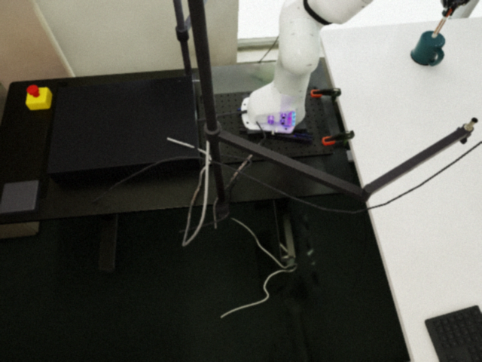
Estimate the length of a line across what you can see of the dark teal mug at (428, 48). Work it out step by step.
Actual size: about 11.8 cm
Edge pixels: (417, 41), (443, 57)
Size in the image = sqrt((443 - 417)^2 + (57 - 41)^2) = 31 px
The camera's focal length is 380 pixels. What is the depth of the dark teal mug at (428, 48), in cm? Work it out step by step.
Depth = focal length * actual size / size in the image = 380 * 11.8 / 31 = 144.6 cm
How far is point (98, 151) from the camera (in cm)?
123.7
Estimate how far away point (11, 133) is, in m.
1.351
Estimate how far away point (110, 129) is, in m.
1.278
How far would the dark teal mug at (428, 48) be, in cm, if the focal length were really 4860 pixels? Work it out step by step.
Depth = focal length * actual size / size in the image = 4860 * 11.8 / 31 = 1849.9 cm
